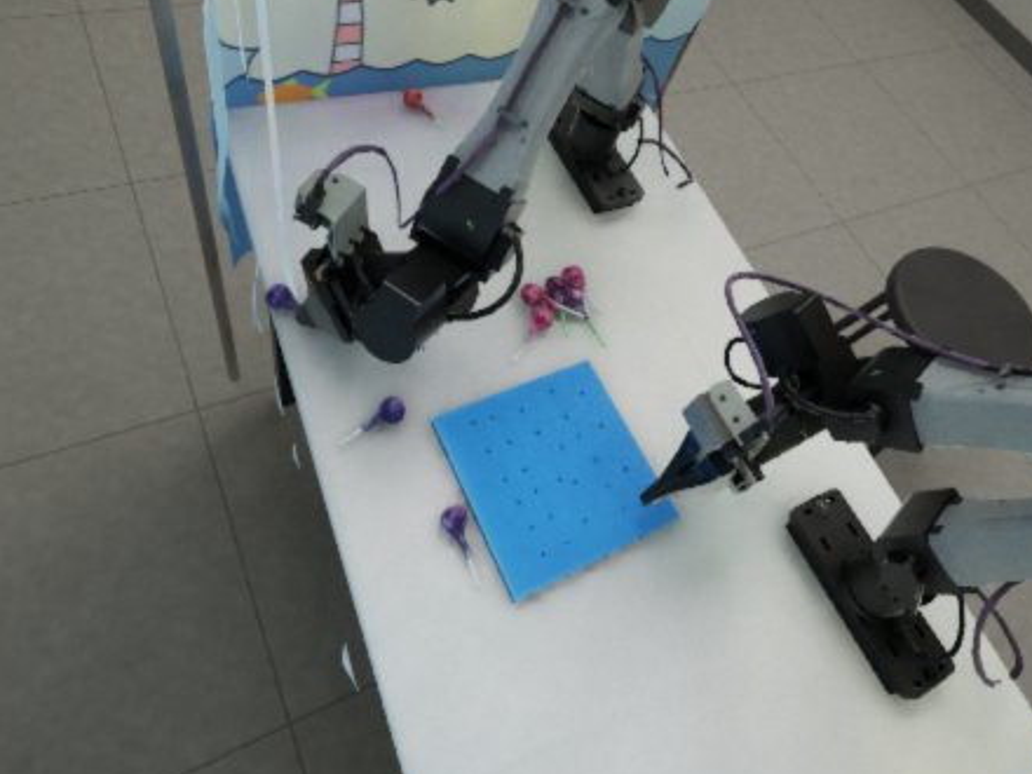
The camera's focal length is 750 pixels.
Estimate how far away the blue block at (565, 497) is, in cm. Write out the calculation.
True size ≈ 19.3 cm
Opposite edges: (511, 389), (596, 560)
Size in the image = sqrt((596 - 511)^2 + (560 - 389)^2) = 191 px
Distance from the camera = focal length * true size / size in the image = 750 * 19.3 / 191 = 75.8 cm
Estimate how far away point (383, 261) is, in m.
0.688
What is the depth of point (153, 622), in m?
1.260
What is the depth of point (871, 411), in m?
0.591
